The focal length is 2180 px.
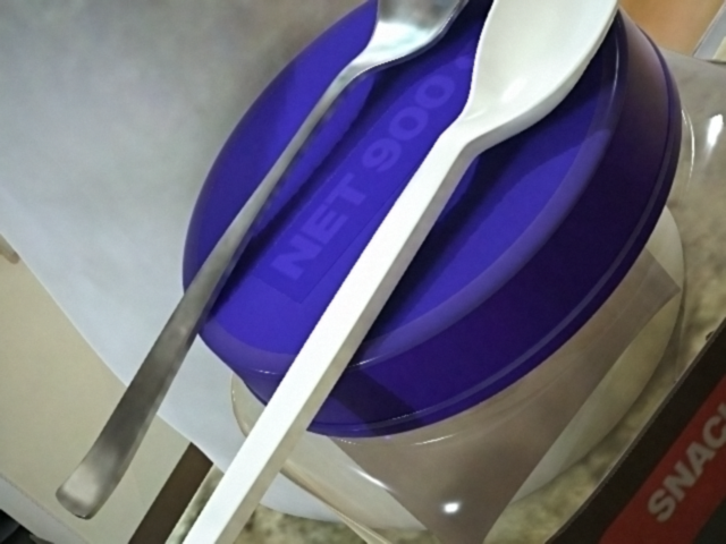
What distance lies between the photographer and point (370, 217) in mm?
449

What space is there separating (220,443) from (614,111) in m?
0.231

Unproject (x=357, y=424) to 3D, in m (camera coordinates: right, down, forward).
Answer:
(-0.001, 0.031, 0.441)

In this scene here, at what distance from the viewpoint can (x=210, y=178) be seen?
493 mm

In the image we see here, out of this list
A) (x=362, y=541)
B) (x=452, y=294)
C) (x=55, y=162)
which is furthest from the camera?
(x=362, y=541)

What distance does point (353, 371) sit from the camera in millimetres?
425

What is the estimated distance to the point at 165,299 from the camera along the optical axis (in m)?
0.566

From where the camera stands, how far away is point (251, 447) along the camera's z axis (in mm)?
424

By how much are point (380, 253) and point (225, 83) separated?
106mm

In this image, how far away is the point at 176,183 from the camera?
1.745ft

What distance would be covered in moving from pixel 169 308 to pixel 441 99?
13.7 centimetres

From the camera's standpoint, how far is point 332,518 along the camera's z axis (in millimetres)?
662

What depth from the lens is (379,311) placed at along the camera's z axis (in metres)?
0.425

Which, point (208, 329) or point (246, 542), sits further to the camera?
point (246, 542)

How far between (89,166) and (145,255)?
0.112 ft

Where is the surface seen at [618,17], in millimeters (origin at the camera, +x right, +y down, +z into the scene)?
(52, -52, 441)

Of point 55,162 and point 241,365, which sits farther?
point 55,162
